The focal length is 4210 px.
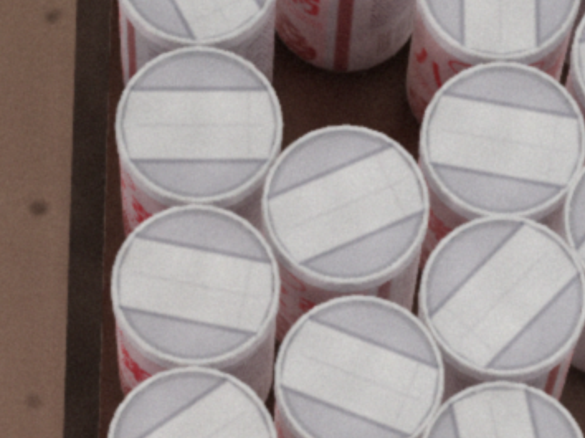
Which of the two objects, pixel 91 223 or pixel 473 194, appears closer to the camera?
pixel 473 194

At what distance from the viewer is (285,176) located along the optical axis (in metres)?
1.649

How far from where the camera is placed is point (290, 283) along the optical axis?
1.664 m

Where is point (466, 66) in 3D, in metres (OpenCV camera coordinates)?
(0.070, -0.061, 1.683)

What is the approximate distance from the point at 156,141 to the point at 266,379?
0.120 metres

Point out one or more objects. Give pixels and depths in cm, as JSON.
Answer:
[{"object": "can", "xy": [199, 258], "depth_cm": 163.8}]

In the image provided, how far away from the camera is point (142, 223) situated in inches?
64.58

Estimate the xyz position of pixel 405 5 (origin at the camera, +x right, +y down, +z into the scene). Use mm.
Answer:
(47, -88, 1744)

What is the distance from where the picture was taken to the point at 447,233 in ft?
5.541

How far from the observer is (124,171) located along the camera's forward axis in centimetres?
167.1

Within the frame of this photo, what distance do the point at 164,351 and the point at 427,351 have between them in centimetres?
10.2

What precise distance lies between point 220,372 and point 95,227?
15.7 centimetres

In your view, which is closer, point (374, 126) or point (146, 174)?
point (146, 174)

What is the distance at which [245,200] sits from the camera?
65.46 inches

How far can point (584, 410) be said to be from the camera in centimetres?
174.5

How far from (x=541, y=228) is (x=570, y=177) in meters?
0.025

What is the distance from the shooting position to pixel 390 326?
5.350ft
